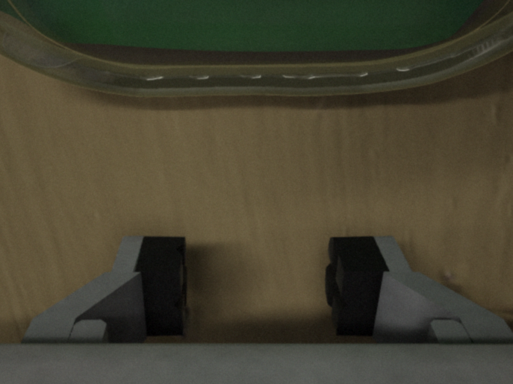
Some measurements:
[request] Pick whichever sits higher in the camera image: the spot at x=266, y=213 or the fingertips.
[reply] The spot at x=266, y=213.
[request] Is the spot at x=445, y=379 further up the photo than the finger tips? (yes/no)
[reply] No.
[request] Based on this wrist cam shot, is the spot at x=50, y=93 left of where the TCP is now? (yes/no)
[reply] Yes.
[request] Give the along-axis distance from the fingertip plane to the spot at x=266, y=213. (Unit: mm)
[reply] Approximately 22 mm.
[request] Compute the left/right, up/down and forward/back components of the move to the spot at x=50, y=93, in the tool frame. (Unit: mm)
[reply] 53 mm to the left, then 34 mm up, then 26 mm forward.
